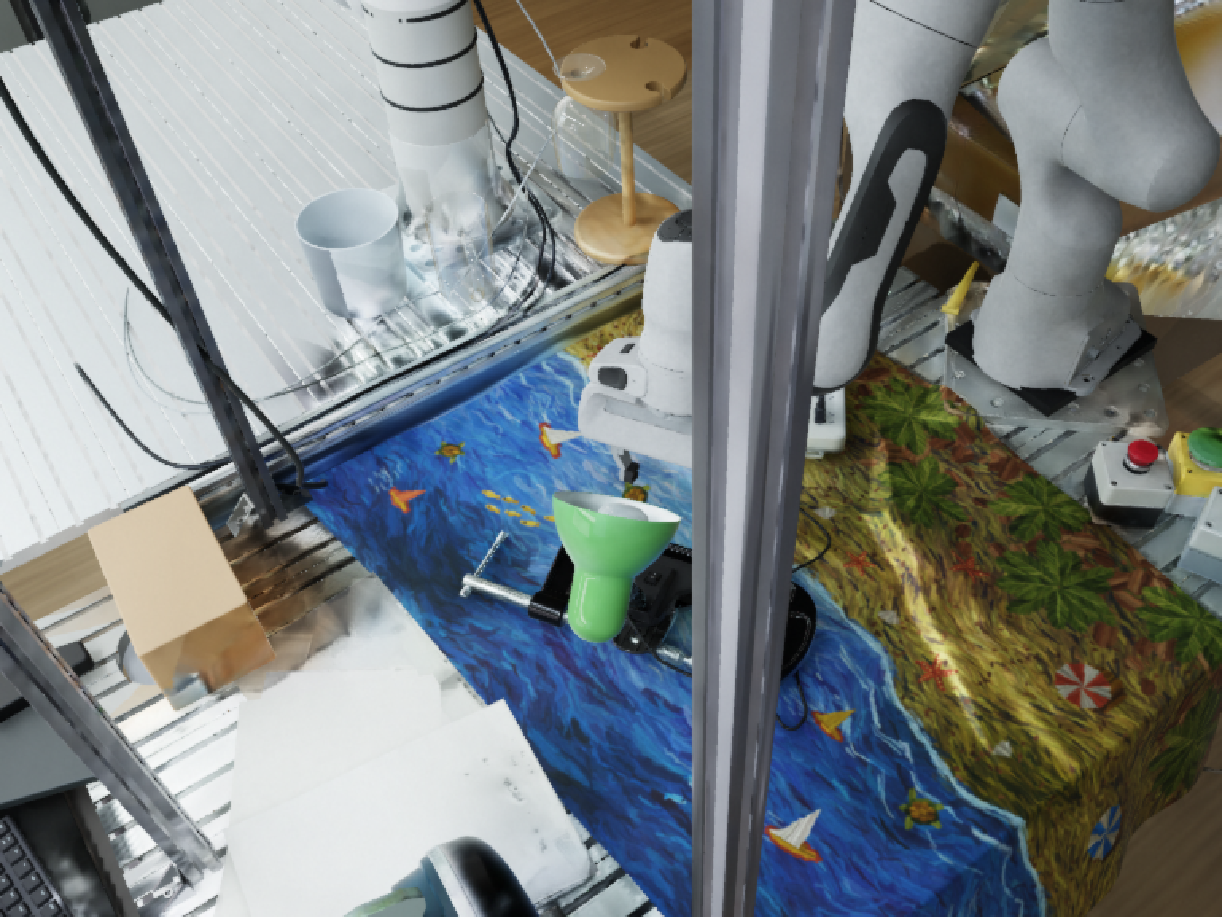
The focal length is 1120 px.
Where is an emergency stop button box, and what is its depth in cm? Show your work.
Position in the image: (1116, 483)
Edges: (1083, 483), (1173, 483)
Apparent size = 1173 − 1083 = 90 px
True size ≈ 10.1 cm
Depth = focal length × true size ÷ apparent size = 1120 × 10.1 ÷ 90 = 125.7 cm
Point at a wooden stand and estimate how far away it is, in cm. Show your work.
Position in the image: (656, 67)
Edges: (623, 35), (623, 262)
Apparent size = 262 − 35 = 227 px
True size ≈ 28.8 cm
Depth = focal length × true size ÷ apparent size = 1120 × 28.8 ÷ 227 = 142.1 cm
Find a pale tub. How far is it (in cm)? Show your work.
Position in the image: (368, 268)
Edges: (337, 191), (378, 315)
Apparent size = √((378 − 337)² + (315 − 191)²) = 131 px
True size ≈ 17.0 cm
Depth = focal length × true size ÷ apparent size = 1120 × 17.0 ÷ 131 = 145.3 cm
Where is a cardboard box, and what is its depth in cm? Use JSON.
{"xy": [179, 639], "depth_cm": 110.5}
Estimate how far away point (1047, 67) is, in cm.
117.5
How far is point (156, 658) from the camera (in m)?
1.105
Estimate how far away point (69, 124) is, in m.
1.821
